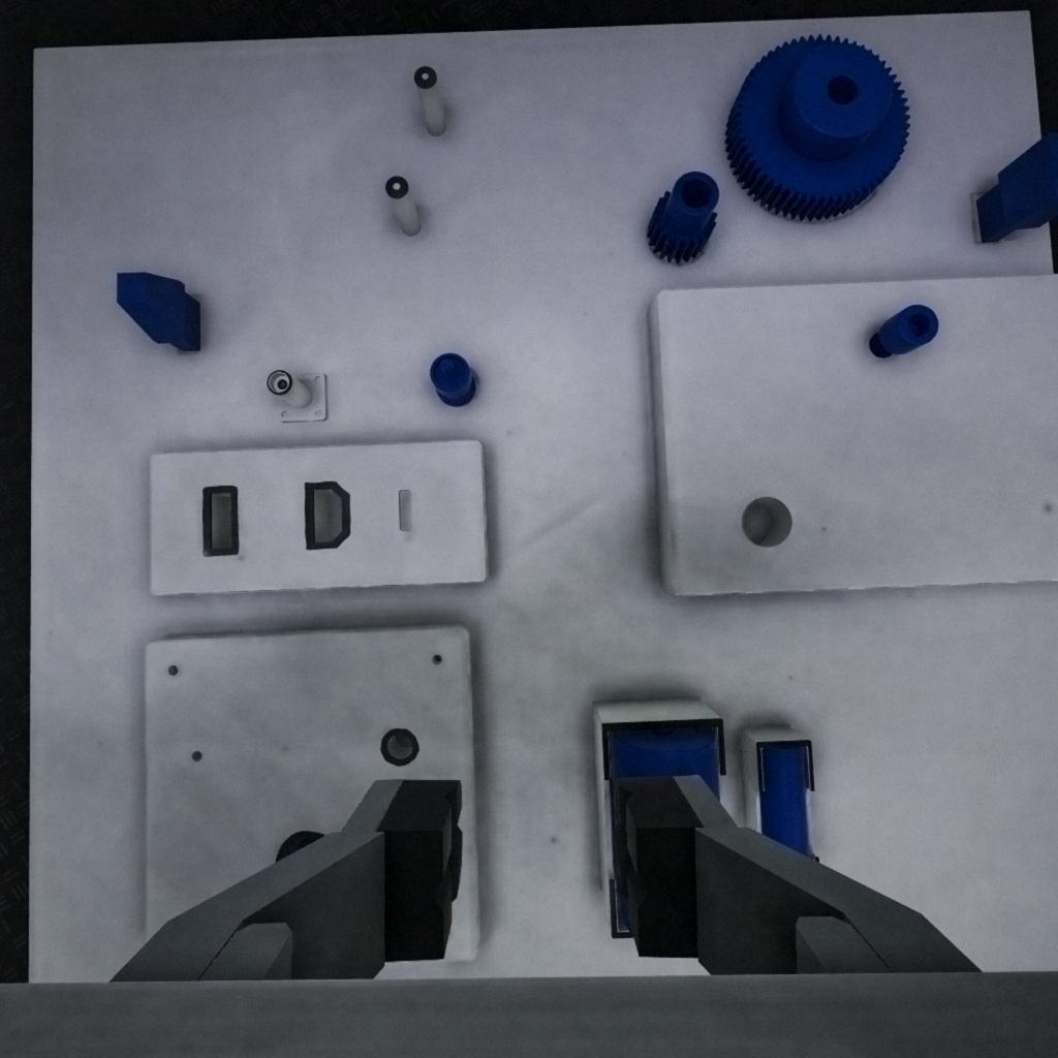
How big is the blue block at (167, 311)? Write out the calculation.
True span ≈ 2.6 cm
Edges: (125, 311), (200, 311)
Apparent span = 200 − 125 = 75 px
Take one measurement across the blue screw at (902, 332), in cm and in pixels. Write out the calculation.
True span ≈ 1.3 cm
Edges: (894, 315), (912, 350)
Apparent span = √((912 − 894)² + (350 − 315)²) = 39 px
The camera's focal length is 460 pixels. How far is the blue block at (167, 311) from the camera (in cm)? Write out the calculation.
Depth = focal length × true span / apparent span = 460 × 2.6 / 75 = 15.9 cm
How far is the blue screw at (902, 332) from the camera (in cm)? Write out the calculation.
Depth = focal length × true span / apparent span = 460 × 1.3 / 39 = 15.3 cm
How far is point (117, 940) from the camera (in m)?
0.161
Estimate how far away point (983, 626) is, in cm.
16.5
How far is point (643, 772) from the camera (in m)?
0.134
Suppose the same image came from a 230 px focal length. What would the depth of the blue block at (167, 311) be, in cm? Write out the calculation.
Depth = focal length × true span / apparent span = 230 × 2.6 / 75 = 8.0 cm
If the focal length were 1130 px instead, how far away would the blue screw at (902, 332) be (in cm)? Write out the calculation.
Depth = focal length × true span / apparent span = 1130 × 1.3 / 39 = 37.7 cm
